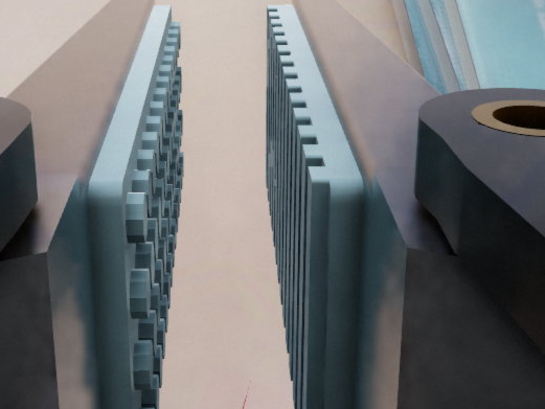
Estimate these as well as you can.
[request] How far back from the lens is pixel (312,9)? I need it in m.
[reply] The camera sees pixel (312,9) at a depth of 0.101 m.
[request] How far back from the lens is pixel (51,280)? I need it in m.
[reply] The camera sees pixel (51,280) at a depth of 0.043 m.
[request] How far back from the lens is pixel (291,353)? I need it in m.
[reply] The camera sees pixel (291,353) at a depth of 0.075 m.
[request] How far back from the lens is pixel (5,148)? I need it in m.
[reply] The camera sees pixel (5,148) at a depth of 0.041 m.
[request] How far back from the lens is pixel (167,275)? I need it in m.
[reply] The camera sees pixel (167,275) at a depth of 0.083 m.
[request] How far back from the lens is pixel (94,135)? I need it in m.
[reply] The camera sees pixel (94,135) at a depth of 0.061 m.
